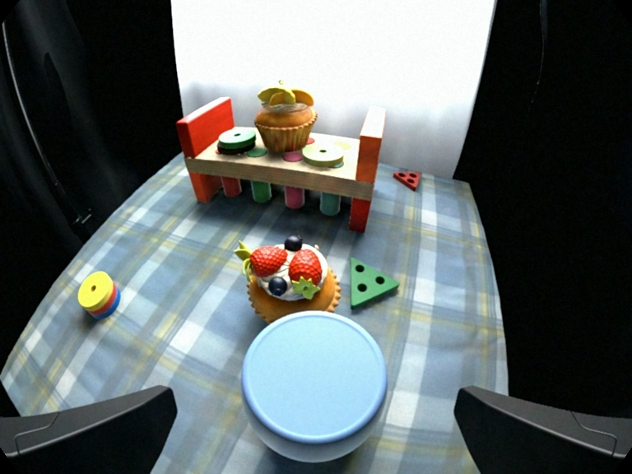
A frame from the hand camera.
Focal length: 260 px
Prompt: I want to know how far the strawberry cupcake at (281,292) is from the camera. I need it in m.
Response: Approx. 0.160 meters

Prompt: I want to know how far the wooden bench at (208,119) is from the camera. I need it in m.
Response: Approx. 0.271 meters

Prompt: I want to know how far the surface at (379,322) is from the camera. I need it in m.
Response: Approx. 0.207 meters

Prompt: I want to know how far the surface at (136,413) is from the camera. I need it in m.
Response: Approx. 0.041 meters

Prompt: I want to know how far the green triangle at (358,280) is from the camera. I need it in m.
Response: Approx. 0.228 meters

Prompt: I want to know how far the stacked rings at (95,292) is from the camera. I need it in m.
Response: Approx. 0.184 meters

